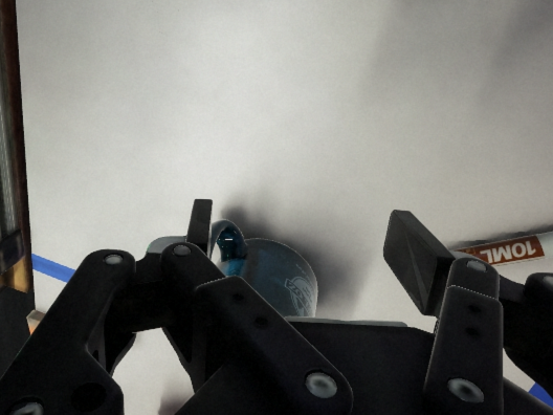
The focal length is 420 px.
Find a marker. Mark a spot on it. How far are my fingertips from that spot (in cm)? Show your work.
Where the fingertips would meet: pixel (298, 218), depth ≈ 17.4 cm
Marker: pixel (531, 245), depth ≈ 28.9 cm
Forward = object depth − fingertip depth = 28.9 − 17.4 = 11.5 cm
Right of the fingertips ≈ 17.9 cm
Down from the fingertips ≈ 3.4 cm
Straight-line distance = √(forward² + right² + down²) = √(11.5² + 17.9² + 3.4²) = 21.5 cm
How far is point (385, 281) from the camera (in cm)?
35.1
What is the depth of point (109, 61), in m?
0.341
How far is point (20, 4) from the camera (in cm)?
34.4
